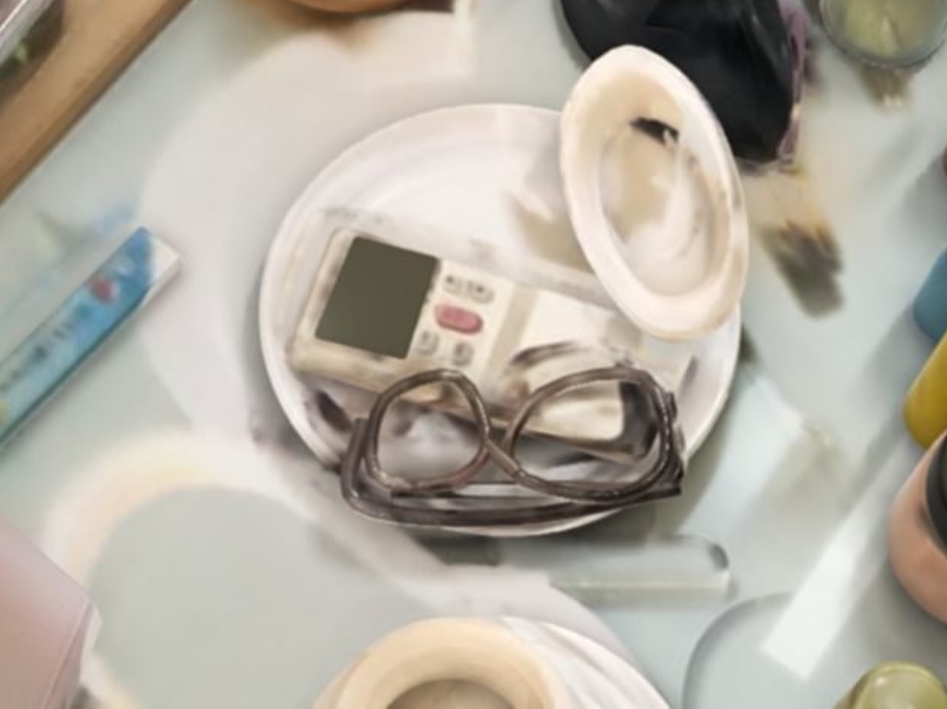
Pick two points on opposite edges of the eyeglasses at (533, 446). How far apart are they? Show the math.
Real size ~ 12.7 cm
Edge pixels: (347, 448), (686, 445)
Apparent size = sqrt((686 - 347)**2 + (448 - 445)**2) = 339 px
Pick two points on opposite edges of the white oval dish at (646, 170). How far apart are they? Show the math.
Real size ~ 6.6 cm
Edge pixels: (572, 222), (736, 167)
Apparent size = sqrt((736 - 572)**2 + (222 - 167)**2) = 173 px
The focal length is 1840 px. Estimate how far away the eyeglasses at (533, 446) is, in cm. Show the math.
Depth = focal length * real size / apparent size = 1840 * 12.7 / 339 = 68.9 cm
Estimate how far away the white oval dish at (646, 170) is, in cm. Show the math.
Depth = focal length * real size / apparent size = 1840 * 6.6 / 173 = 70.2 cm
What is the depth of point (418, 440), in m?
0.713
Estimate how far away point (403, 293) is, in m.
0.716
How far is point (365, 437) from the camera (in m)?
0.683
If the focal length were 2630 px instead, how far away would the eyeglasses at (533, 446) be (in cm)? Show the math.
Depth = focal length * real size / apparent size = 2630 * 12.7 / 339 = 98.5 cm
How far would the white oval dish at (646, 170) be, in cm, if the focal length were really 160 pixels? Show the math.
Depth = focal length * real size / apparent size = 160 * 6.6 / 173 = 6.1 cm
